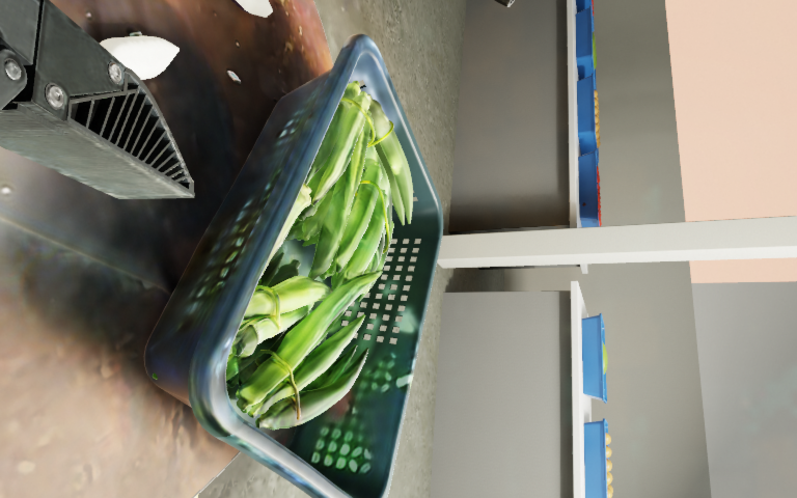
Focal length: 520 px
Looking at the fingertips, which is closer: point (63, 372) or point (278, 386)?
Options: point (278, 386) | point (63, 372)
point (63, 372)
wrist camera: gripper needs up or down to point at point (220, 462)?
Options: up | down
down
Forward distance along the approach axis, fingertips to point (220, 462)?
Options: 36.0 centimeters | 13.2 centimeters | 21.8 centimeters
21.8 centimeters
